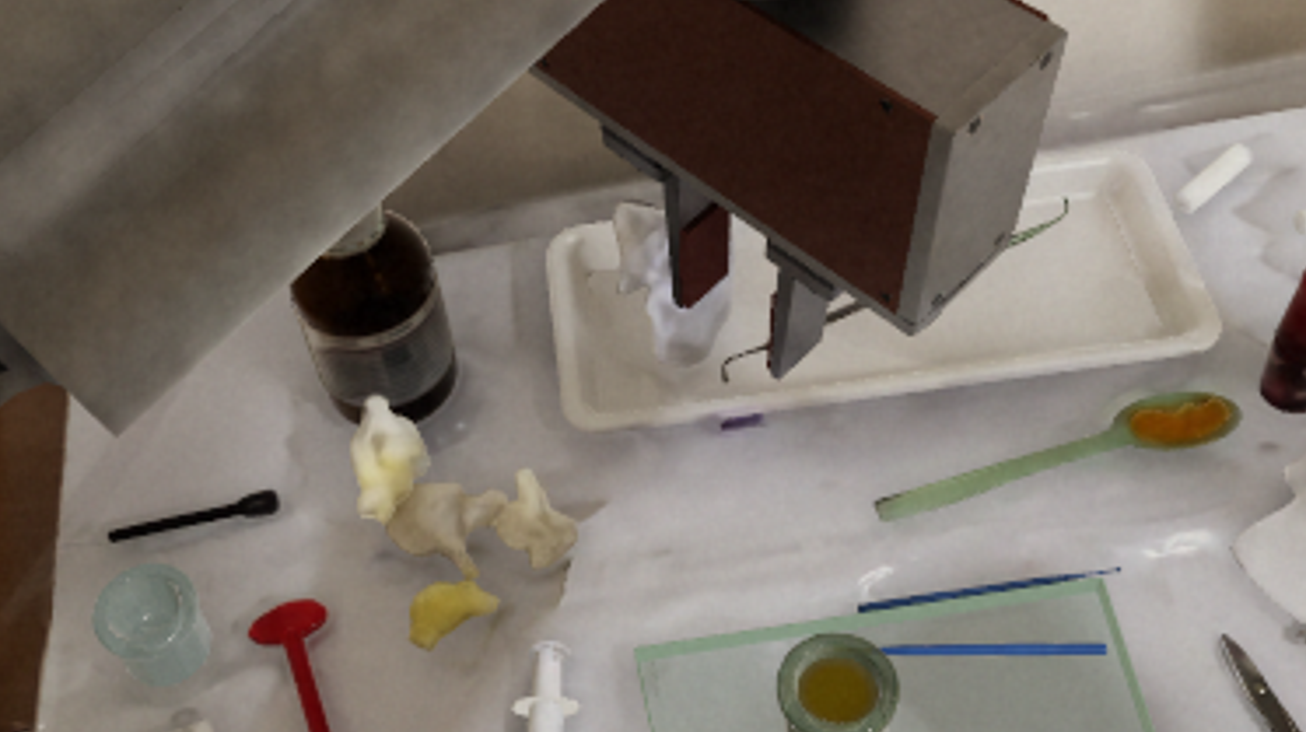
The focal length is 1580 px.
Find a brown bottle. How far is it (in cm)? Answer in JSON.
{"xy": [404, 320], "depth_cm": 55.7}
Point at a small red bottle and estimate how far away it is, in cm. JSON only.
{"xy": [1297, 387], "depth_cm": 54.2}
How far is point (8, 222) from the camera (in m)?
0.194
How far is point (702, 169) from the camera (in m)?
0.451
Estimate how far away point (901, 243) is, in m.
0.400
